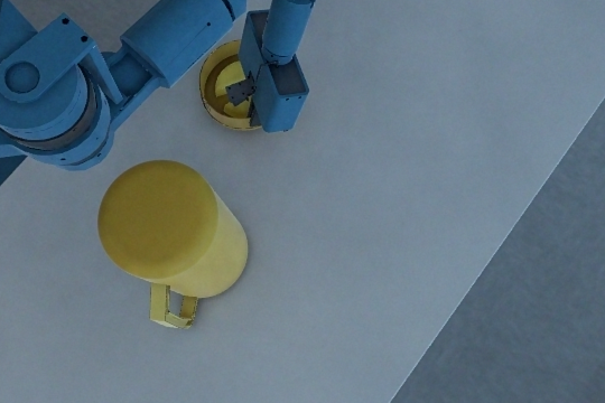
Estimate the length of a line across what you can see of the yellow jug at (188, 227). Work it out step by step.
Real size ≈ 14.2 cm
Endpoints: (125, 270), (225, 203)
Apparent size = √((225 - 125)² + (270 - 203)²) = 120 px
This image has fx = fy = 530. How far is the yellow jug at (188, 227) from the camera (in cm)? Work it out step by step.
Distance = focal length · real size / apparent size = 530 · 14.2 / 120 = 62.7 cm
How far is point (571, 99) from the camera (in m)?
0.85
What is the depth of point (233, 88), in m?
0.74
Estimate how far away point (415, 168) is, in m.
0.84
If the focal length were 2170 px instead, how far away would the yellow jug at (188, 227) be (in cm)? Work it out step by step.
Distance = focal length · real size / apparent size = 2170 · 14.2 / 120 = 256.8 cm
